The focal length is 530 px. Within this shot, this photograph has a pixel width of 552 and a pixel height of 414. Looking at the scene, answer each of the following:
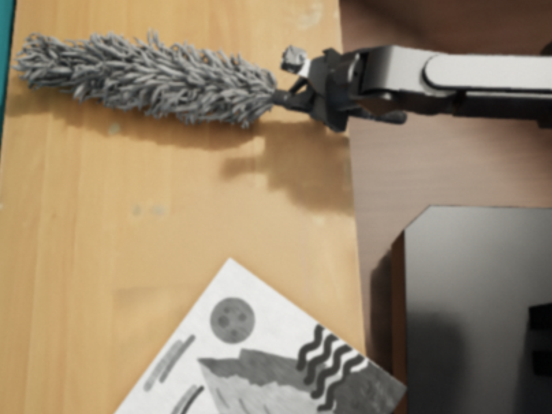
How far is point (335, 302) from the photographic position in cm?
78.5

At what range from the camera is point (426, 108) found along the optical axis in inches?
26.90

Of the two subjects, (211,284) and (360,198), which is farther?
(360,198)

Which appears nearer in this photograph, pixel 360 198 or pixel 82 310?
pixel 82 310

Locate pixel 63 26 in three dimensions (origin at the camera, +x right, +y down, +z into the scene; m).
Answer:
(-0.391, -0.332, 0.936)

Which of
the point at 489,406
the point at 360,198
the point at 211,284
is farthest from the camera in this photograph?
the point at 360,198

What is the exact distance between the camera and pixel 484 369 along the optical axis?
122.2cm

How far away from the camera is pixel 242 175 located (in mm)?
842

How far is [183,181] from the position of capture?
846 mm

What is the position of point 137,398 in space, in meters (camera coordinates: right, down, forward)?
(-0.198, 0.273, 0.742)

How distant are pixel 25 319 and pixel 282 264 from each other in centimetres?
41.5

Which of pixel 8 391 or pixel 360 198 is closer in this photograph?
pixel 8 391

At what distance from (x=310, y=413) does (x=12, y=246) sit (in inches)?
21.09

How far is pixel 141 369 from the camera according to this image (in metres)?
0.776

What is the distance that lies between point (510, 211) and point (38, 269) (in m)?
1.049

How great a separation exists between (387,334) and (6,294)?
1.014m

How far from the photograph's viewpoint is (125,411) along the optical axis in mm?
739

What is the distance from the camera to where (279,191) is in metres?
0.832

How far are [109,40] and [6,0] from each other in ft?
1.105

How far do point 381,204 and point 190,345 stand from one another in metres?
0.948

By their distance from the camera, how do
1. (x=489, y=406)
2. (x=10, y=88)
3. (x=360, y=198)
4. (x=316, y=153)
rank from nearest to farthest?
(x=316, y=153), (x=10, y=88), (x=489, y=406), (x=360, y=198)

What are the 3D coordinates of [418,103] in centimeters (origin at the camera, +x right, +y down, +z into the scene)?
(17.3, -12.8, 67.3)

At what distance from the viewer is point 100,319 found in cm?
79.8
